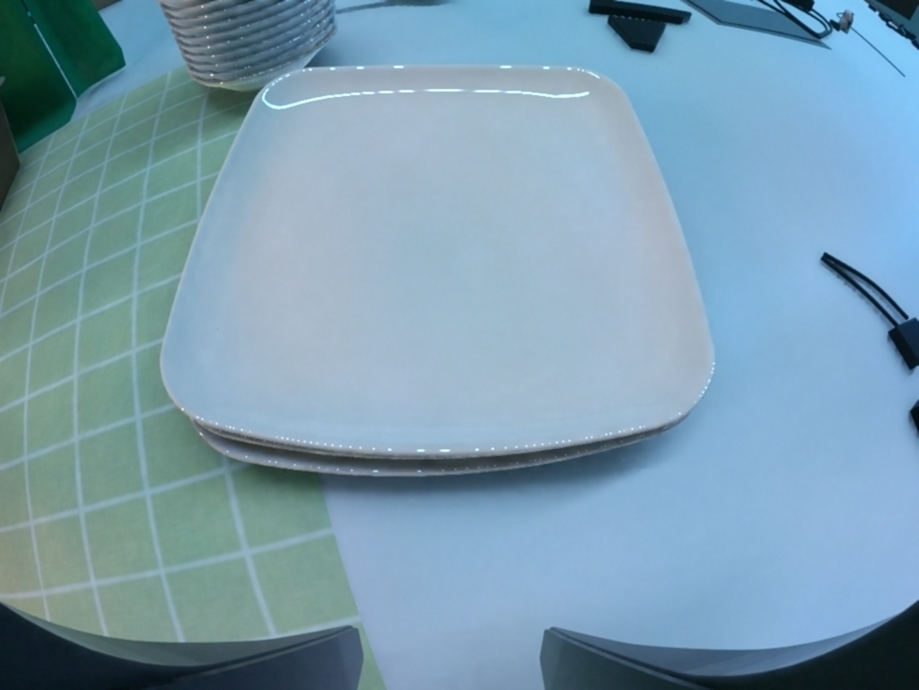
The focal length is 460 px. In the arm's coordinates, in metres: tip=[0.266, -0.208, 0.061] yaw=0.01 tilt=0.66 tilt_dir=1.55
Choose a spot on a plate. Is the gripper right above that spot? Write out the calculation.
Plate: at (514, 311)
Where the gripper would land: (450, 599)
Error right in the image: about 0.026 m
Error up in the image: about 0.119 m
Image right, in the arm's axes = (cos(yaw), sin(yaw)) = (cos(0.01), sin(0.01)) = (1.000, 0.010)
Image up, in the arm's axes = (-sin(yaw), cos(yaw)) = (-0.010, 1.000)
Move = error right * image right + error up * image up = 0.026 * (1.000, 0.010) + 0.119 * (-0.010, 1.000) = (0.025, 0.119) m
New position = tip + move = (0.266, -0.208) + (0.025, 0.119) = (0.291, -0.089) m
Distance to move = sqrt(0.025^2 + 0.119^2) = 0.122 m
Lined up (within 0.02 m)? 0.122 >= 0.02, so no
